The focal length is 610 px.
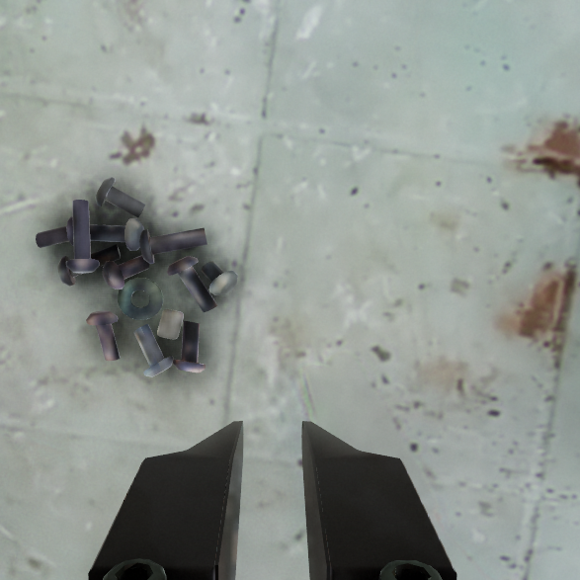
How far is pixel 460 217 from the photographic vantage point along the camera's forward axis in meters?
0.18

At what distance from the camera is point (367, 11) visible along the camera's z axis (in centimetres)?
17.0

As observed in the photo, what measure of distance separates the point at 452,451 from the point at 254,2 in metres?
0.14

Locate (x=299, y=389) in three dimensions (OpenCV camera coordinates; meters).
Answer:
(0.003, 0.029, 0.181)

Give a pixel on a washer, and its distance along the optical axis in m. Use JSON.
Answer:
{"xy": [126, 294], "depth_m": 0.174}

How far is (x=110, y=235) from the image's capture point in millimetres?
168

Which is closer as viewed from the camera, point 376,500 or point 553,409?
point 376,500

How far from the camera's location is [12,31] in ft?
0.55

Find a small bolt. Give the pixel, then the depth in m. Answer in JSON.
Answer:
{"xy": [109, 353], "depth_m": 0.173}

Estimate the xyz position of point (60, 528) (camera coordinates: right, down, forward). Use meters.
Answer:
(-0.069, 0.071, 0.184)

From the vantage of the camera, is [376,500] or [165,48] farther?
[165,48]

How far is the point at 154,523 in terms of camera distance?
6.8 cm

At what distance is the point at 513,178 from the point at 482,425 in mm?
73

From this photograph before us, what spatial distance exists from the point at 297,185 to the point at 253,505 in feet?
0.32

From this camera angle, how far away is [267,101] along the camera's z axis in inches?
6.75

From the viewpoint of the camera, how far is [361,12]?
0.557 ft

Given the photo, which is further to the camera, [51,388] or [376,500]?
[51,388]

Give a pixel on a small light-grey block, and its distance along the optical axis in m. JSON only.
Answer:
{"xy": [173, 322], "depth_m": 0.173}

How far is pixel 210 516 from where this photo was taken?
0.07m

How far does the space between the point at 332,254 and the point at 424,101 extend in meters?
0.05
